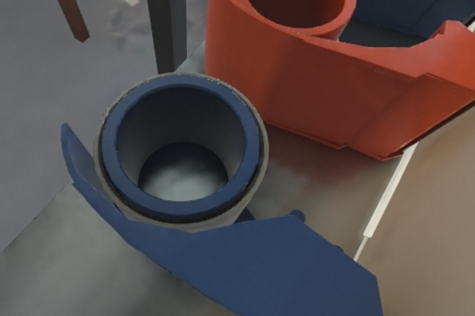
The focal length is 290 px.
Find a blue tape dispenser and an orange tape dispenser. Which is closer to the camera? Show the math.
Blue tape dispenser: at (246, 280), depth ≈ 10.4 cm
Orange tape dispenser: at (350, 102), depth ≈ 16.6 cm
Comparison: 10.4 < 16.6
Answer: blue tape dispenser
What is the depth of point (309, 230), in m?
0.111
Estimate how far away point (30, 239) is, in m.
0.180
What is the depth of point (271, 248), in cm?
10.8
